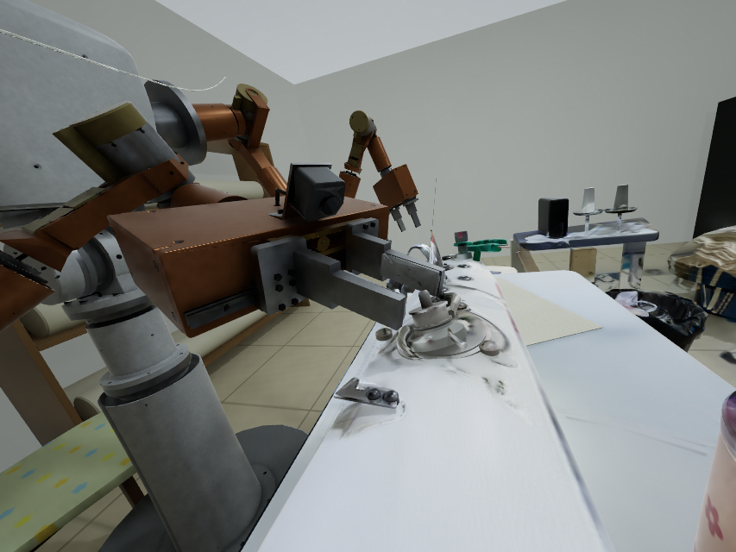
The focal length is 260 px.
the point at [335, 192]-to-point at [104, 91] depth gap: 31.9 centimetres.
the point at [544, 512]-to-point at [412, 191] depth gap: 62.0 centimetres.
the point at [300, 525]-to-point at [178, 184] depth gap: 20.1 centimetres.
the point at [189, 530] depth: 58.9 centimetres.
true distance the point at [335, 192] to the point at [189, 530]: 80.2 centimetres.
